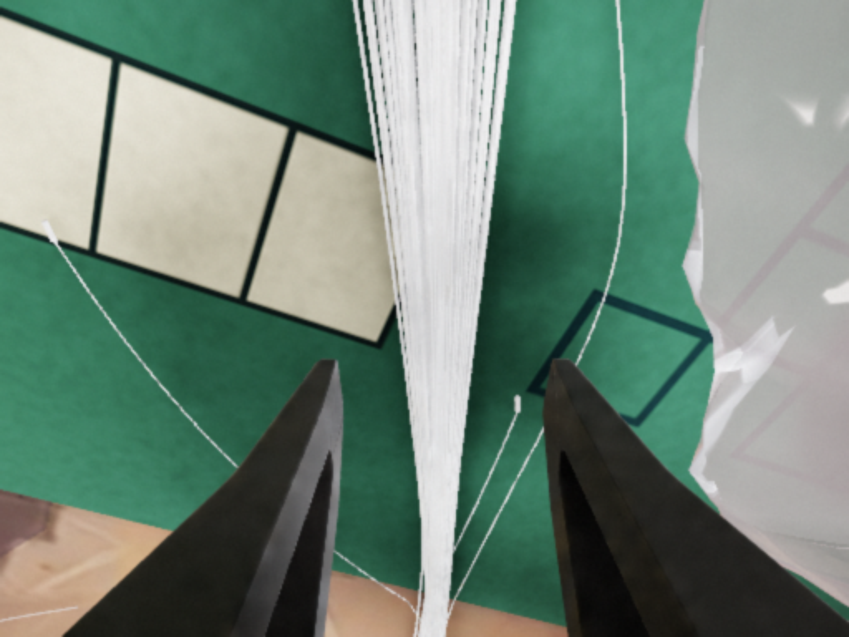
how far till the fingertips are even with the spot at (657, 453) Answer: 2.3cm forward.
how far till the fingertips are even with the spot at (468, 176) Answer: 2.9cm forward.
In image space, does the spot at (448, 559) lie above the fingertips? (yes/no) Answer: No.
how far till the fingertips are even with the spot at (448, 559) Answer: 1.1cm forward.
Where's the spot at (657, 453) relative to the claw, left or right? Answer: I'm going with right.
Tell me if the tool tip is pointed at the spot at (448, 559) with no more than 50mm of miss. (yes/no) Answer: no
